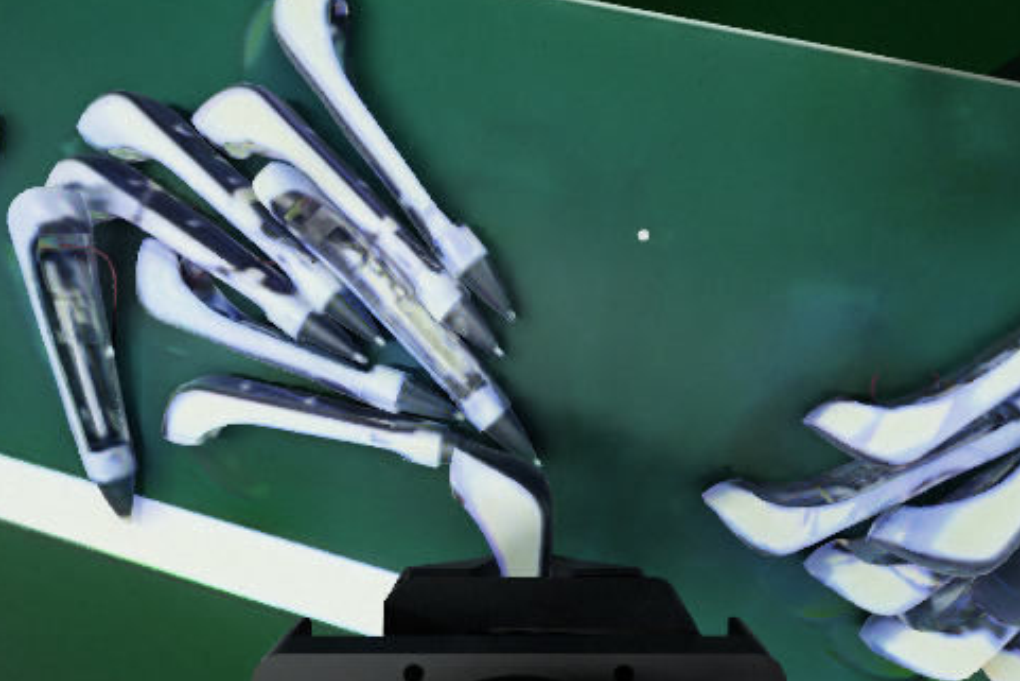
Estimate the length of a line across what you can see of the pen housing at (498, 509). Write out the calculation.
Actual size ≈ 3.2 cm
Endpoints: (464, 509), (555, 509)
Size in the image = 555 - 464 = 91 px
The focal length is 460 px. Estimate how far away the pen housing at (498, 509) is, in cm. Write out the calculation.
Distance from the camera = focal length * actual size / size in the image = 460 * 3.2 / 91 = 16.2 cm
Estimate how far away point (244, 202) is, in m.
0.22
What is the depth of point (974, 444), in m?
0.20
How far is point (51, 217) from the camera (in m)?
0.21
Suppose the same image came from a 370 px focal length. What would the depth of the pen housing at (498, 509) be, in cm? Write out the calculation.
Distance from the camera = focal length * actual size / size in the image = 370 * 3.2 / 91 = 13.0 cm
